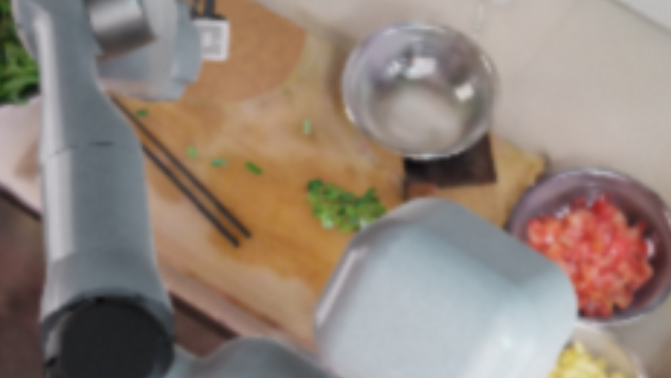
the steel bowl near x=393, y=68 depth value (m): 3.1
lens-to-surface at x=611, y=184 distance (m): 3.0
the surface at x=181, y=143 vs the surface at x=143, y=283 farther: surface at x=181, y=143
the surface at x=666, y=225 camera range (m): 3.0
distance camera to the surface at x=669, y=85 (m): 3.1
the surface at x=628, y=207 distance from lens (m): 3.0
the surface at x=283, y=114 range from camera (m): 3.0
3D distance between the steel bowl near x=393, y=68 and the surface at x=628, y=207 (m): 0.3
